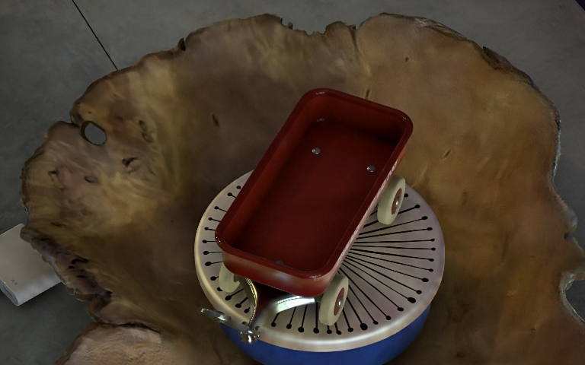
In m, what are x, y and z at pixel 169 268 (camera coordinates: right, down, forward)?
(-0.053, 0.037, 0.933)

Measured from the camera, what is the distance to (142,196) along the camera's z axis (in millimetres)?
944

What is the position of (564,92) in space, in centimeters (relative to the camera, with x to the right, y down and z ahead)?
(12.9, -4.3, 103.2)

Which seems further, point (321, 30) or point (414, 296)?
point (321, 30)

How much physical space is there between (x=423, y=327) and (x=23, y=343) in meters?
0.171

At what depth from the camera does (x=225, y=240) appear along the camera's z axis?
85.7 cm

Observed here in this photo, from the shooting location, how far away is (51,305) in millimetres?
944

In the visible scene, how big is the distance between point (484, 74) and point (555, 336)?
0.148 m

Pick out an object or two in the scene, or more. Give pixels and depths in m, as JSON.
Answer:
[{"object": "red toy wagon", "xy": [331, 134], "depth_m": 0.911}]

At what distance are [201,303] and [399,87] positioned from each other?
143mm

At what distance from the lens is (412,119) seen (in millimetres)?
983

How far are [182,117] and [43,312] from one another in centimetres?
10.8

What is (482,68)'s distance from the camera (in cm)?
97.3

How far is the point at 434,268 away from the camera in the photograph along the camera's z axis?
35.19 inches

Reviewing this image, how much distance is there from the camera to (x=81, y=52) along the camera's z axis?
1056 millimetres

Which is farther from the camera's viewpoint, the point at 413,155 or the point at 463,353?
the point at 413,155

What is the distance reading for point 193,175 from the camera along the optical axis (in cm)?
96.0

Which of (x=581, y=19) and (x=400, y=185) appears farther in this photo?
(x=581, y=19)
